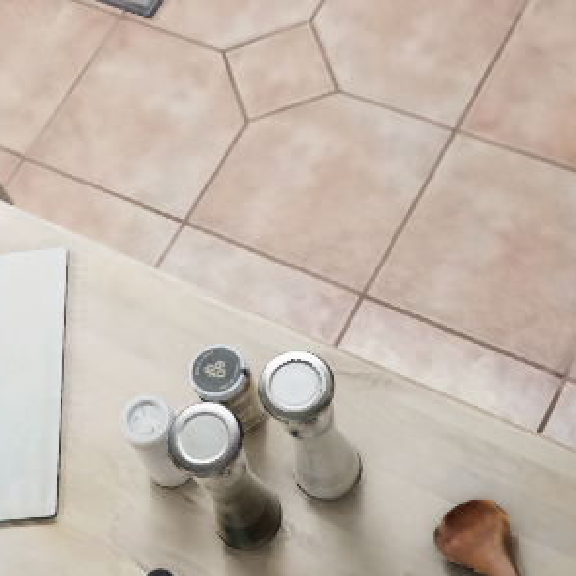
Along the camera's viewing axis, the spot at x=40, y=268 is 1.6m out.
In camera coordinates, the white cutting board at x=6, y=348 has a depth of 1.5m.
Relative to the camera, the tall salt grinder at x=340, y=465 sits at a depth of 1.4m.
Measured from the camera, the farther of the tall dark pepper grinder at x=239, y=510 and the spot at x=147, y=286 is the spot at x=147, y=286.
